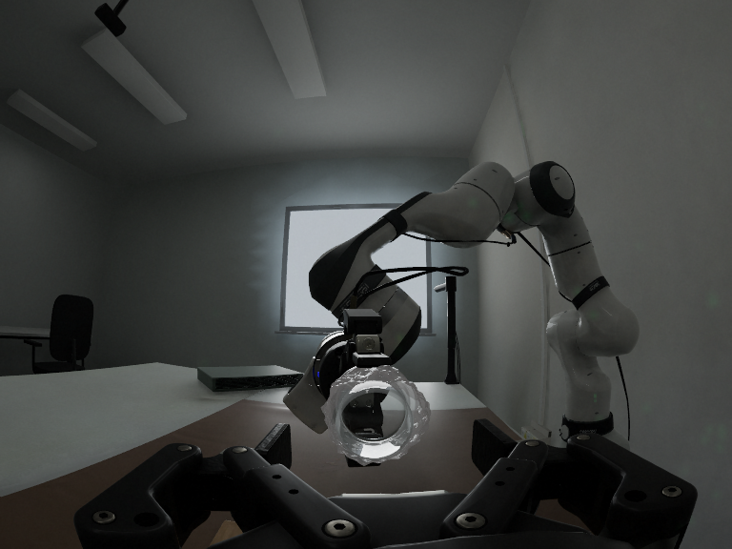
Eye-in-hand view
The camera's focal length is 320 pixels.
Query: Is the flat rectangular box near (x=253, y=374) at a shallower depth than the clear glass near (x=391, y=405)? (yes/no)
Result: no
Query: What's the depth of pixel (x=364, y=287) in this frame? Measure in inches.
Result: 17.1
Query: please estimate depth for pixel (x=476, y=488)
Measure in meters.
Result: 0.062
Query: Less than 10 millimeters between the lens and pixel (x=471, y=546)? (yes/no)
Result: no
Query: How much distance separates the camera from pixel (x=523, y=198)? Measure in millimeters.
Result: 549
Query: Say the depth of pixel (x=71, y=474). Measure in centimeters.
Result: 28.9
